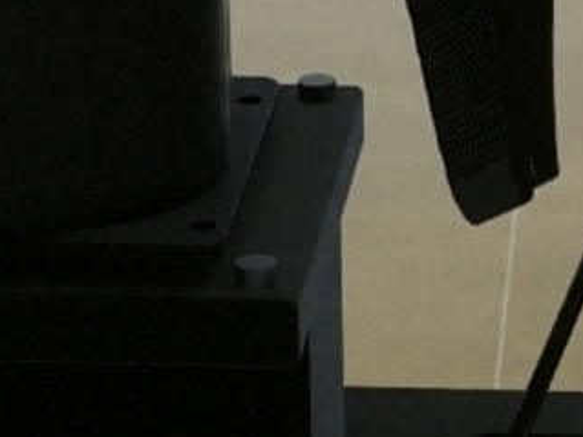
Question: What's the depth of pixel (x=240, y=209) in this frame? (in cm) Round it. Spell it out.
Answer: Eighty-two centimetres

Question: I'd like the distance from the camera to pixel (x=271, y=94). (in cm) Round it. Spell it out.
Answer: Eighty-seven centimetres

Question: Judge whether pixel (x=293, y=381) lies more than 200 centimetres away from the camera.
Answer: No

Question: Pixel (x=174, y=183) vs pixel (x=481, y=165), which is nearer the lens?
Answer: Pixel (x=481, y=165)

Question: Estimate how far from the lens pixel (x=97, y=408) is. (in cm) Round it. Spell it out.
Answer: Eighty-seven centimetres

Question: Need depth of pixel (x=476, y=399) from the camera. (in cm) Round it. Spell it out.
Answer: Ninety-five centimetres

